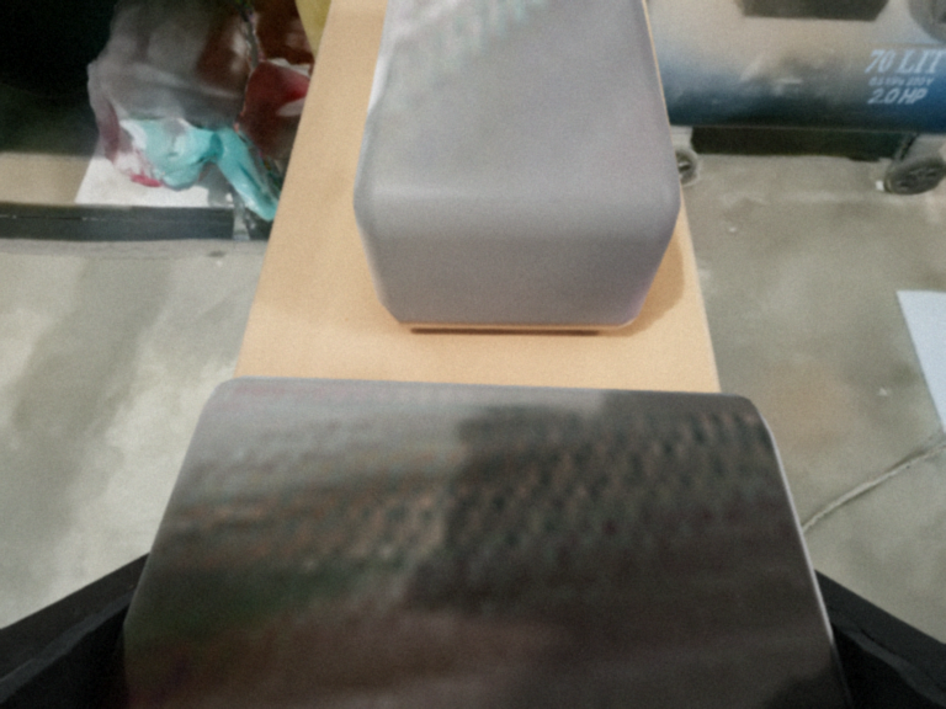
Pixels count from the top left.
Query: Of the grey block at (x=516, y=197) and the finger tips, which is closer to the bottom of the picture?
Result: The finger tips.
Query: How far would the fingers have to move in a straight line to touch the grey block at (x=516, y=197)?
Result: 68 mm.
